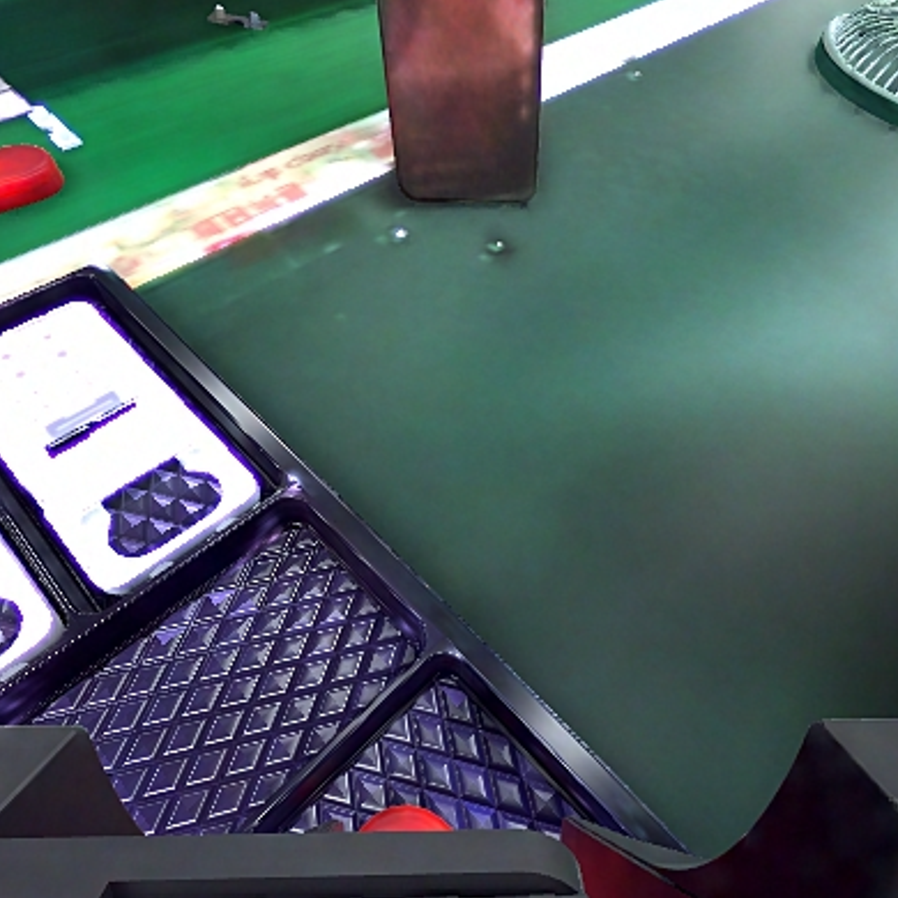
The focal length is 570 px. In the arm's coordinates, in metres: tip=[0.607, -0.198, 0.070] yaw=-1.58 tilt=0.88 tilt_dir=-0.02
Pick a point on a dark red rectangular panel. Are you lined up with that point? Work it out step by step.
Dark red rectangular panel: pixel (443, 137)
Going straight down, the gripper lands at: (452, 833)
Offset right in the picture ≈ -0.011 m
Offset up in the picture ≈ 0.319 m
Picture right, in the arm's axes = (cos(yaw), sin(yaw)) = (cos(-1.58), sin(-1.58)) = (-0.009, -1.000)
Picture up, in the arm's axes = (-sin(yaw), cos(yaw)) = (1.000, -0.009)
Move = offset right × picture right + offset up × picture up = -0.011 × (-0.009, -1.000) + 0.319 × (1.000, -0.009) = (0.319, 0.008) m
New position = tip + move = (0.607, -0.198) + (0.319, 0.008) = (0.926, -0.190) m
Distance to move = √(0.319² + 0.008²) = 0.319 m
Lined up (within 0.02 m)? 0.319 ≥ 0.02, so no
